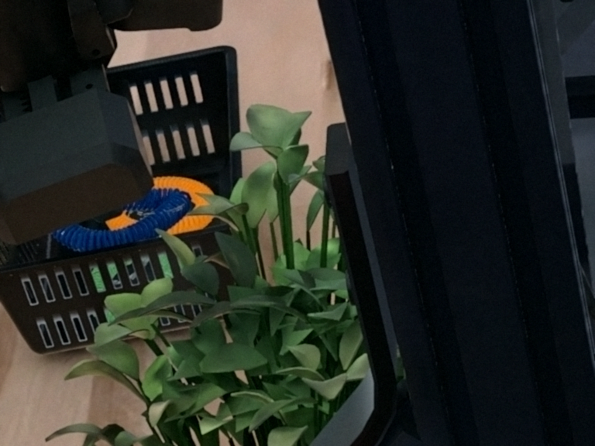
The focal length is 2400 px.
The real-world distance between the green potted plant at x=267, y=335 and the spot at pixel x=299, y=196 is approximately 450 millimetres.
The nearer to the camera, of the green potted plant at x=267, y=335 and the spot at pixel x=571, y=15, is the green potted plant at x=267, y=335.
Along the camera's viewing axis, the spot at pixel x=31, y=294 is 1021 millimetres out.
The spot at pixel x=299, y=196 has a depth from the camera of 1066 millimetres.
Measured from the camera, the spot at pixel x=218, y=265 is 965 millimetres away.
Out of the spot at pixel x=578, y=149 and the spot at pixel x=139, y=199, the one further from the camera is the spot at pixel x=578, y=149.
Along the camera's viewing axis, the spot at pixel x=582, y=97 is 2544 millimetres out.
